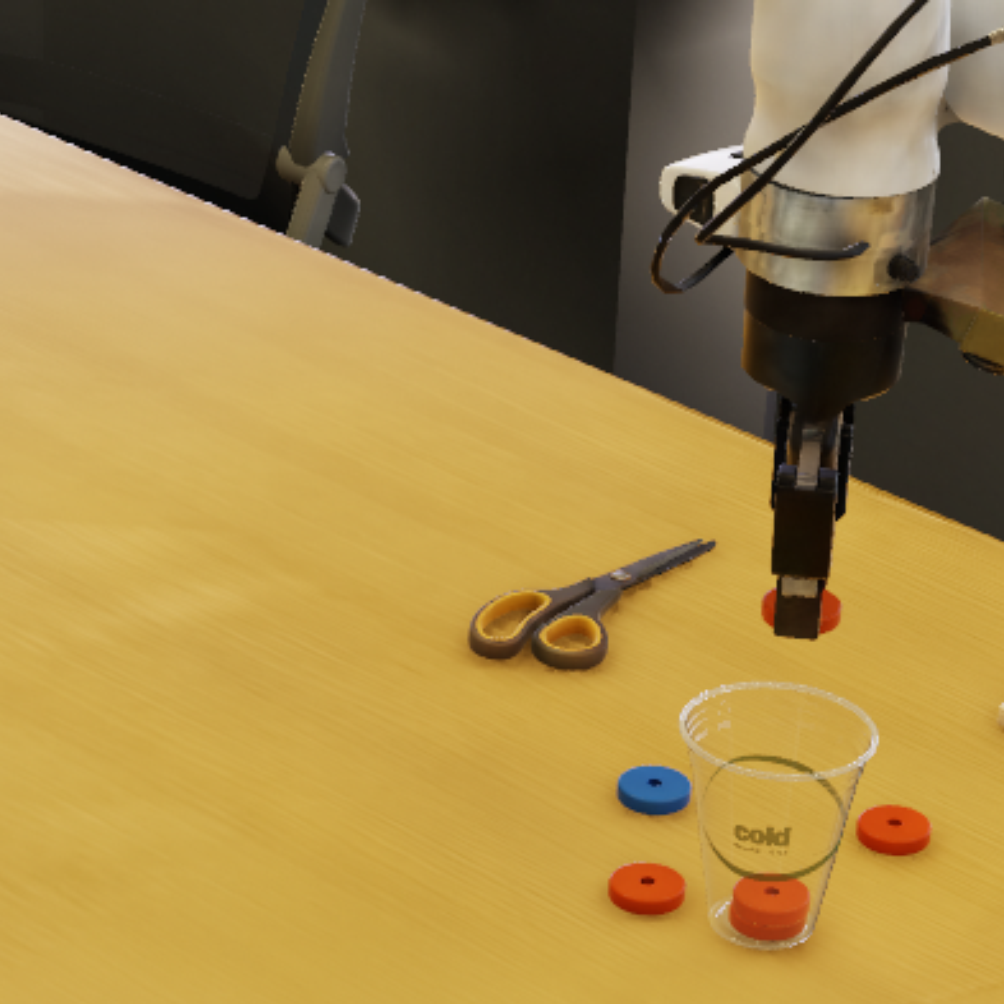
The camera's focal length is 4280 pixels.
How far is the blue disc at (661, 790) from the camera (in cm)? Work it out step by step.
Physical size ≈ 3.9 cm
Opposite edges: (615, 790), (691, 790)
Size in the image = 691 − 615 = 76 px
Depth = focal length × physical size ÷ size in the image = 4280 × 3.9 ÷ 76 = 219.6 cm
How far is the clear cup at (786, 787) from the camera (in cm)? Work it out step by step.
Physical size ≈ 12.4 cm
Opposite edges: (771, 682), (809, 935)
Size in the image = √((809 − 771)² + (935 − 682)²) = 256 px
Depth = focal length × physical size ÷ size in the image = 4280 × 12.4 ÷ 256 = 207.3 cm
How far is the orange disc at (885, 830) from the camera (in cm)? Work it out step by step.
Physical size ≈ 3.9 cm
Opposite edges: (855, 830), (931, 830)
Size in the image = 931 − 855 = 76 px
Depth = focal length × physical size ÷ size in the image = 4280 × 3.9 ÷ 76 = 219.6 cm
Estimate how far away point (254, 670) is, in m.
2.272
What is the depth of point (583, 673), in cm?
229.6
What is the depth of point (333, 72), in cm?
281.9
